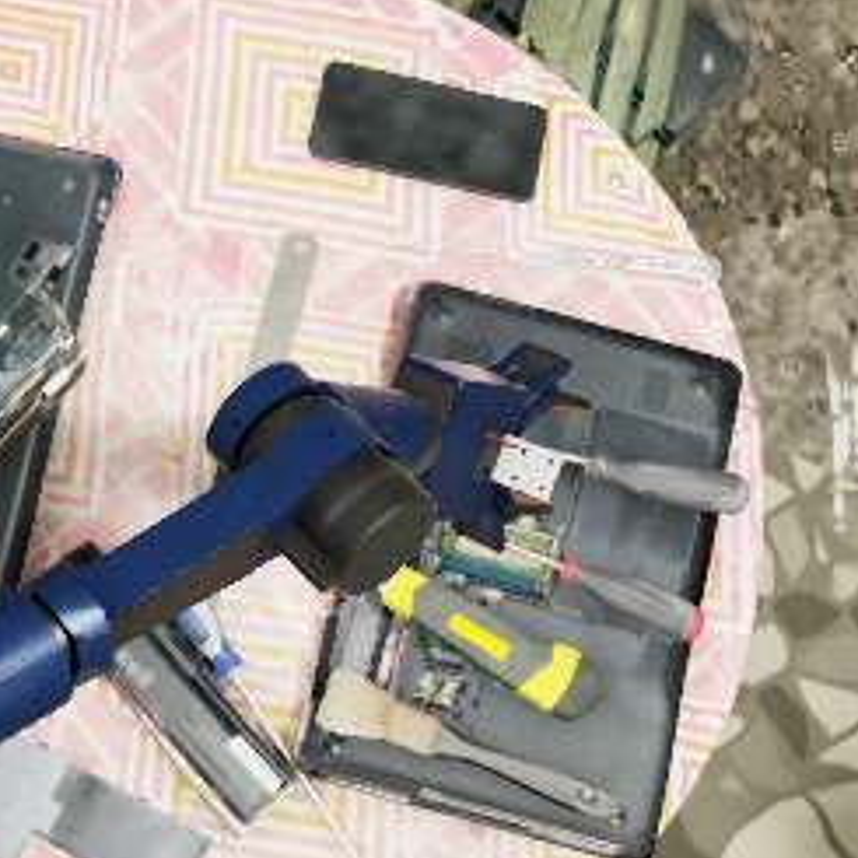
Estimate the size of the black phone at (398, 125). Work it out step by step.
True size: about 16.0 cm
Opposite edges: (315, 107), (542, 156)
Size in the image = sqrt((542 - 315)^2 + (156 - 107)^2) = 232 px
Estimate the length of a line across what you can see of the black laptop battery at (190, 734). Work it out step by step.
True size: about 5.2 cm
Opposite edges: (164, 755), (230, 703)
Size in the image = sqrt((230 - 164)^2 + (755 - 703)^2) = 84 px
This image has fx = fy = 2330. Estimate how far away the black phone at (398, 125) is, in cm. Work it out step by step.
Depth = focal length * true size / size in the image = 2330 * 16.0 / 232 = 160.7 cm
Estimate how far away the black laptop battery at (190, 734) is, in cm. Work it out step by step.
Depth = focal length * true size / size in the image = 2330 * 5.2 / 84 = 144.2 cm
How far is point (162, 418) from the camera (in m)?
1.537
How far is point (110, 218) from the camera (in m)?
1.566
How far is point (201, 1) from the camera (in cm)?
164.8
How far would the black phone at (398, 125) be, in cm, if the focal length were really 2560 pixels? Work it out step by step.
Depth = focal length * true size / size in the image = 2560 * 16.0 / 232 = 176.6 cm
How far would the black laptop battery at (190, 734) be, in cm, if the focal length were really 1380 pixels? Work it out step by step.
Depth = focal length * true size / size in the image = 1380 * 5.2 / 84 = 85.4 cm
